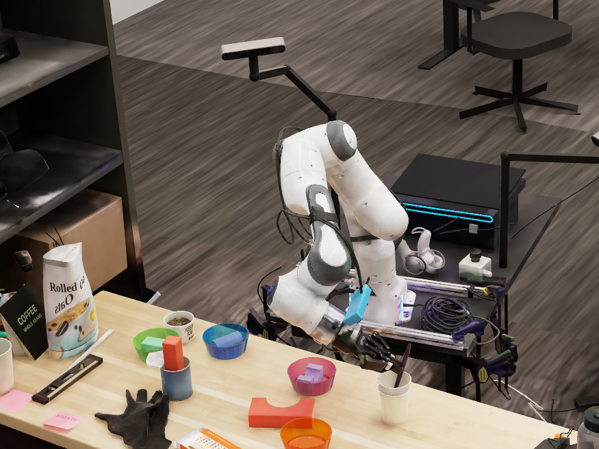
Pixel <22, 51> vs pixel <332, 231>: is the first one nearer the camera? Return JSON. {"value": false}
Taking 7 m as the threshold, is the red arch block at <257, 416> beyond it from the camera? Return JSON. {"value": false}
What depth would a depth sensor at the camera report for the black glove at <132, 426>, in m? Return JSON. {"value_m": 3.49}
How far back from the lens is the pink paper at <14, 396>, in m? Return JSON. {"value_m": 3.67}
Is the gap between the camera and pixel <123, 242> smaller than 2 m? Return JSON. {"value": false}
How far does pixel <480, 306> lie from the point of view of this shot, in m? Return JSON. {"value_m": 4.13}
